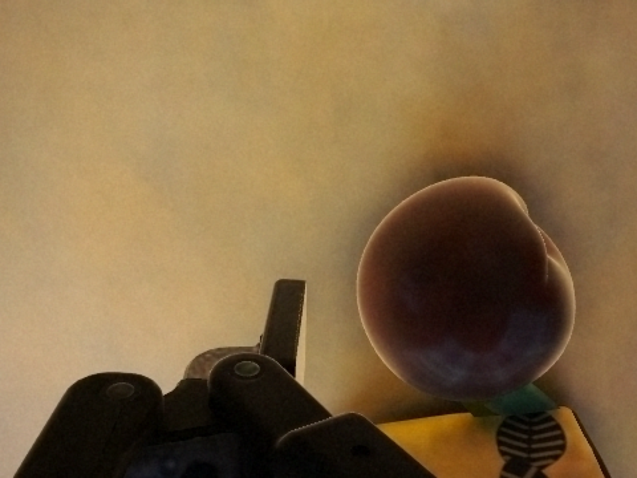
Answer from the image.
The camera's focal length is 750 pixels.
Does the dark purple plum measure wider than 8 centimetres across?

no

